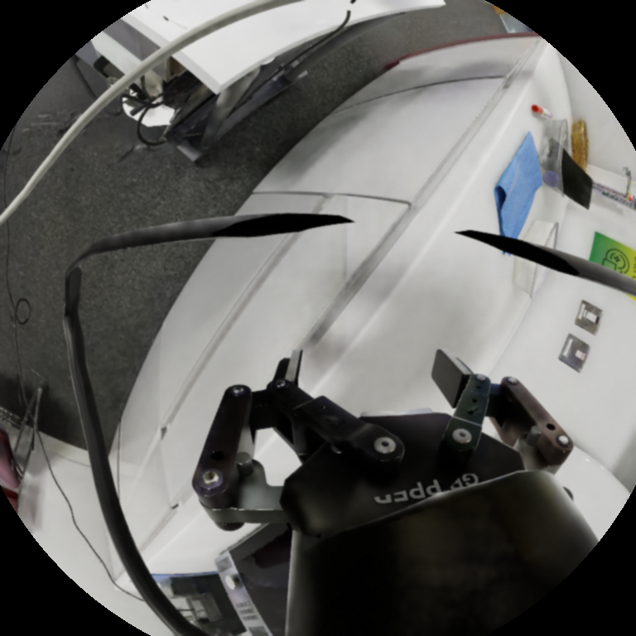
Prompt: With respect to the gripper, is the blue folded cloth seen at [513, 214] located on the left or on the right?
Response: That's right.

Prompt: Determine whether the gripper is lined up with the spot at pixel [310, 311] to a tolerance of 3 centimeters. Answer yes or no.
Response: No.

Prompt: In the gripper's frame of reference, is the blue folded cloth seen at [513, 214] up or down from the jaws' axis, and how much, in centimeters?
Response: In the tool frame, the vertical correction needed to align with the blue folded cloth seen at [513, 214] is 14.2 centimeters up.

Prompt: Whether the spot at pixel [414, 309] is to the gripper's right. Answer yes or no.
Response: Yes.

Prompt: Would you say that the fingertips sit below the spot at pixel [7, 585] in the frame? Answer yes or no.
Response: No.

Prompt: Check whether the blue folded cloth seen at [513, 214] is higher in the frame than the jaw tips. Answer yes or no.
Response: Yes.

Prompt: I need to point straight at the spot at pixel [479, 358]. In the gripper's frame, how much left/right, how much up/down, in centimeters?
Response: In gripper coordinates, pointing the fingers straight at the spot at pixel [479, 358] calls for a shift of 31.7 centimeters to the right and 15.1 centimeters down.

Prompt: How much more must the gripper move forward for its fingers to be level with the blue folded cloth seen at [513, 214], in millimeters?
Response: The blue folded cloth seen at [513, 214] is 158 millimeters ahead.

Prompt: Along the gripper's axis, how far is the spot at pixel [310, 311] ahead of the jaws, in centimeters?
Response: About 11.7 centimeters.

